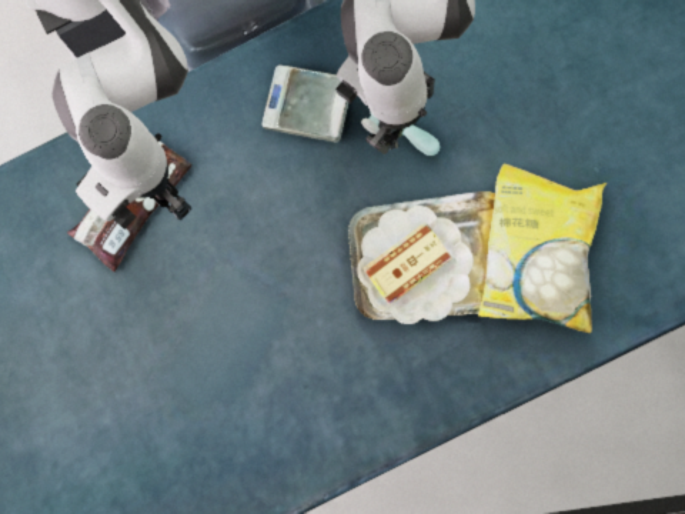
1. Estimate depth: the yellow food bag @ x=525, y=284.
A) 2.37 m
B) 1.45 m
A
2. Which is at less depth: the spot at pixel x=403, y=30 or the digital scale @ x=304, y=104?
A) the spot at pixel x=403, y=30
B) the digital scale @ x=304, y=104
A
3. In three-dimensional space, how far apart are the digital scale @ x=304, y=104 and the light blue toy hammer @ x=427, y=144?
A) 0.21 m
B) 0.09 m
A
4. For my depth test, please say which of the spot at pixel x=368, y=60 and the light blue toy hammer @ x=427, y=144 is the farther object.
A) the spot at pixel x=368, y=60
B) the light blue toy hammer @ x=427, y=144
B
5. Does the spot at pixel x=625, y=157 fall at a range of less than 5.1 m from the camera?
A) Yes
B) No
A
6. Is the separation between the spot at pixel x=358, y=93 and the camera under 5 m?
A) No
B) Yes
B
7. Need depth of the spot at pixel x=411, y=86 from the camera.
A) 1.03 m
B) 2.15 m
C) 4.51 m
B
